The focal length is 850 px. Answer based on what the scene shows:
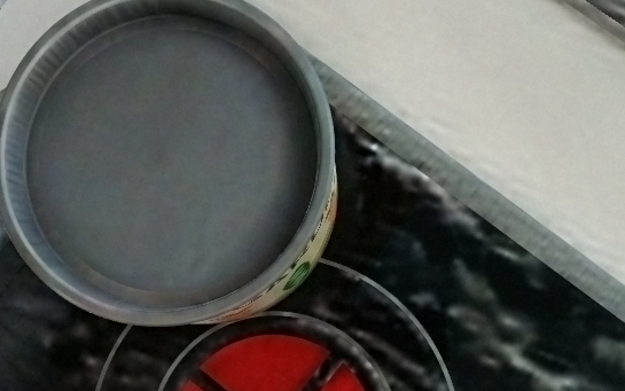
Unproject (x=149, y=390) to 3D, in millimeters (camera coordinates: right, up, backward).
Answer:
(-41, -49, -208)

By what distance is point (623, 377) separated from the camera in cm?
20.3

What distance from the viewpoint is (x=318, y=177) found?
6.23 inches

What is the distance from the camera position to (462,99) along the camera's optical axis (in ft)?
0.72

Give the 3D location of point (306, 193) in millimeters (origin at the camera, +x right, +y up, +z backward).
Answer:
(-1, 0, -166)

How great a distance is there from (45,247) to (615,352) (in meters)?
0.13

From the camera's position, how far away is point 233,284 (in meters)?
0.16

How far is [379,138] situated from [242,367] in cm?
6.7

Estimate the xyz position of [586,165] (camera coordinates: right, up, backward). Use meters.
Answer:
(0.068, 0.007, -0.215)

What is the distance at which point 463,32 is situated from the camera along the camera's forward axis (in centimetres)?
22.2

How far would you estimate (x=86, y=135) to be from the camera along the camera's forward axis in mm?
170

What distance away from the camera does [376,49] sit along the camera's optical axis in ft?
0.73

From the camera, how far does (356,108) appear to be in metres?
0.22

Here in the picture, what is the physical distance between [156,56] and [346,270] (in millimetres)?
72

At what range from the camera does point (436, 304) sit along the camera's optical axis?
20.8 cm
